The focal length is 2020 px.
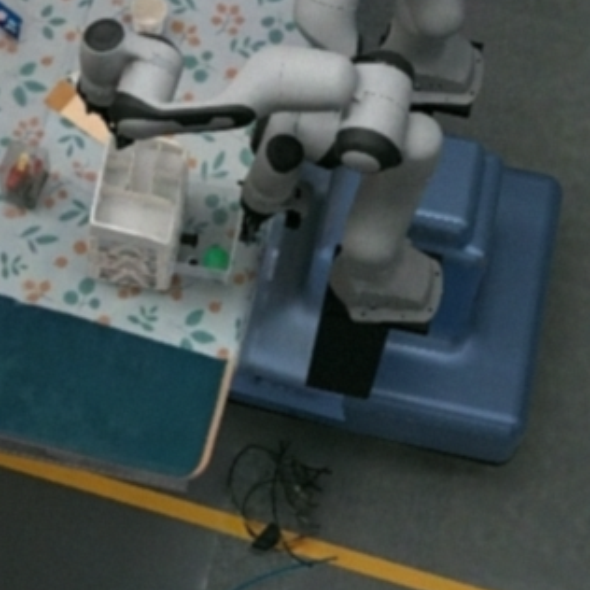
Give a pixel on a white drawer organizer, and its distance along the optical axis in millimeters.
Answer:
[129,228], 3813 millimeters

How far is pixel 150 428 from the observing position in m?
3.858

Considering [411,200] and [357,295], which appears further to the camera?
[357,295]

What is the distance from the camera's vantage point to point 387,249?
362.1 cm

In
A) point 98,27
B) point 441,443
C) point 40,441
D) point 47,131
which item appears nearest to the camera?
point 98,27

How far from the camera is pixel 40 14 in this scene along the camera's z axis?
420.5 cm

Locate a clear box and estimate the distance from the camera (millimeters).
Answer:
(28, 167), 3931 millimeters

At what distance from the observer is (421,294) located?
3.923 metres

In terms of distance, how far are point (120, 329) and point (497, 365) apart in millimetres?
936

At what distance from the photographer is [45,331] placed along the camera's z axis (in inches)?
154.38

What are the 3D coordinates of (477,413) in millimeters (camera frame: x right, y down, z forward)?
(393, 256, 4395)

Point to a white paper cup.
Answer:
[150,15]

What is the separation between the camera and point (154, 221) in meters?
3.825

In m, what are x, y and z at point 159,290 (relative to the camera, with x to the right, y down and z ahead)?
(-0.266, -0.009, 3.974)

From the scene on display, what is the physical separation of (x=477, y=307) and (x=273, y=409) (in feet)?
1.671

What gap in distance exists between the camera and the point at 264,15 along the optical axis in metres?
4.243

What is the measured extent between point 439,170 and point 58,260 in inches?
31.00

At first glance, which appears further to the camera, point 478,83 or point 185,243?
point 478,83

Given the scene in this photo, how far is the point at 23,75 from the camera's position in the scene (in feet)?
13.592

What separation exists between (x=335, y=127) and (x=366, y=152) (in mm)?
332
